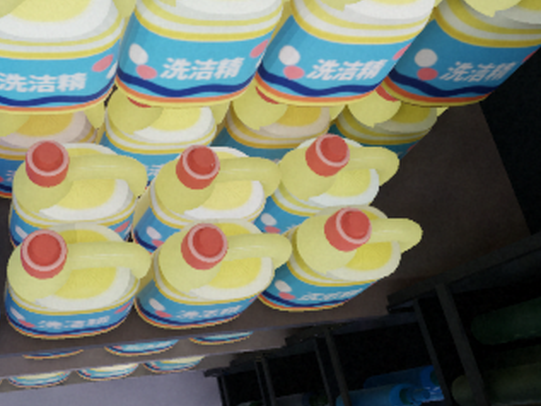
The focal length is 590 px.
distance camera to the surface at [166, 371] (millimetres) ... 1350
distance camera to the surface at [297, 150] (millimetres) ... 690
distance camera to the yellow jug near [33, 5] (millimetres) ... 402
distance camera to the surface at [151, 149] (millimetres) ... 675
distance camera to the surface at [284, 258] (millimetres) ... 628
distance camera to the surface at [14, 57] (millimetres) ... 437
spatial distance the yellow jug near [33, 5] to the surface at [284, 258] (millimetres) ... 353
lens-to-surface at [536, 127] distance (millimetres) ... 958
